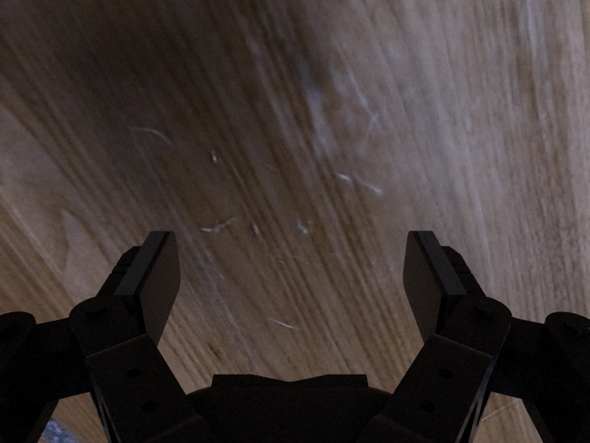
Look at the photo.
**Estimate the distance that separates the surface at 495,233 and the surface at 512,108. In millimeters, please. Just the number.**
66

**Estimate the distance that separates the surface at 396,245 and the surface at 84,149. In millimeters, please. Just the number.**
165

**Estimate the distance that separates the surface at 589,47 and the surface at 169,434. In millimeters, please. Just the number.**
225

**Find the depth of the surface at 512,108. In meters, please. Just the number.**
0.215

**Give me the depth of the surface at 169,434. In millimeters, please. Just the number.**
72

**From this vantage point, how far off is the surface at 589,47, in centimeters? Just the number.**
20.3

